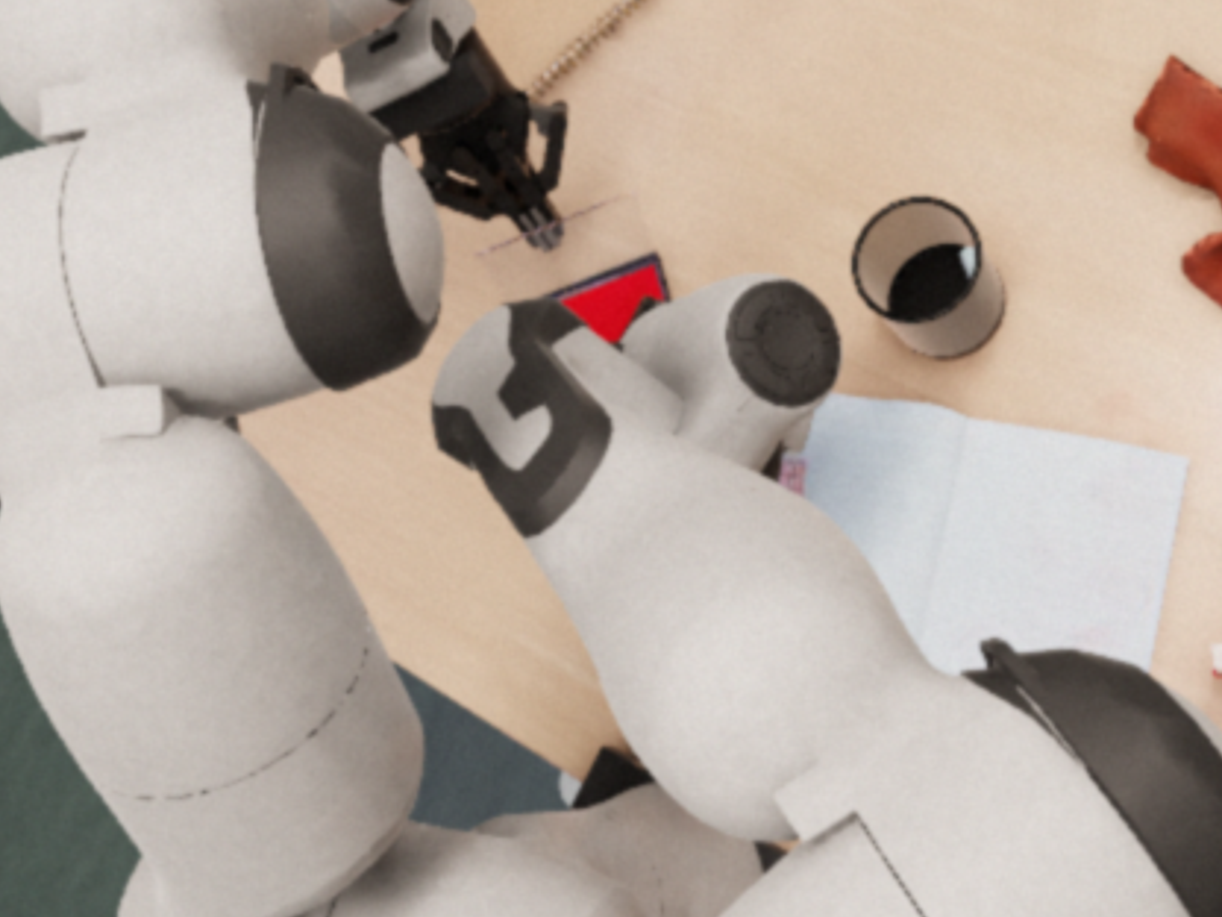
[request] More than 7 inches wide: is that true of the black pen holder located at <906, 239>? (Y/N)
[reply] N.
